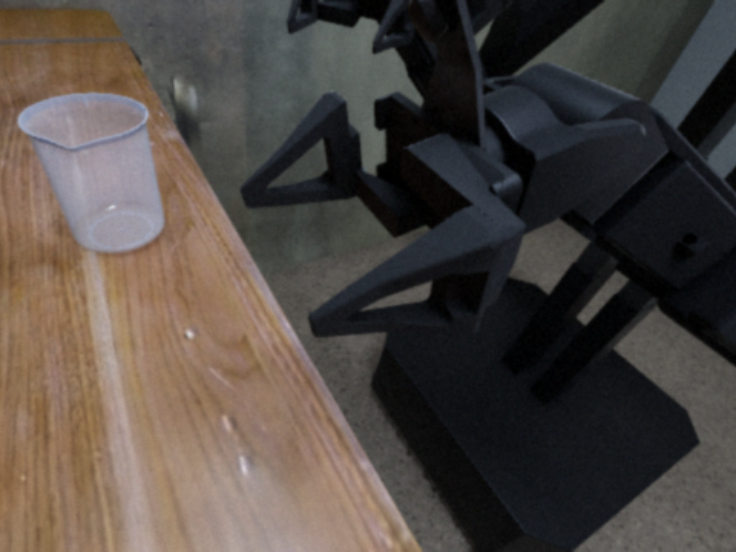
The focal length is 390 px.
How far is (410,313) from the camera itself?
184 mm

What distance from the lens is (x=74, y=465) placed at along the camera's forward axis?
17.7 centimetres

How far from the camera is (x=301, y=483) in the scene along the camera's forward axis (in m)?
0.196

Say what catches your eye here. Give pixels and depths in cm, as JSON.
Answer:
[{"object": "clear measuring cup", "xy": [100, 163], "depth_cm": 22.9}]

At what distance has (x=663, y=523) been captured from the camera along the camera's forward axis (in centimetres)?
113.4

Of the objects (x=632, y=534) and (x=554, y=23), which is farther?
(x=632, y=534)

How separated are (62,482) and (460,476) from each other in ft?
2.975

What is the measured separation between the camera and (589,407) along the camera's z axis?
3.436ft

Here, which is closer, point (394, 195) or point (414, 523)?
point (394, 195)

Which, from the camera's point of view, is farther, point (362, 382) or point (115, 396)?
point (362, 382)

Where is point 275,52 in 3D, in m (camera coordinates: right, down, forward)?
(-0.250, -0.588, 1.014)

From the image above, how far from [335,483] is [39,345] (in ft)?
0.637

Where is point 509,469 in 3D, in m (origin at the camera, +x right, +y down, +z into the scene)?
(0.295, 0.415, 0.883)

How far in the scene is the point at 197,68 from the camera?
0.926m

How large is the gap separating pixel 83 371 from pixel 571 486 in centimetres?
97.5

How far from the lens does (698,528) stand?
3.762 feet

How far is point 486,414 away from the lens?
0.970m

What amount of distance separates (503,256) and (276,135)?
1140mm
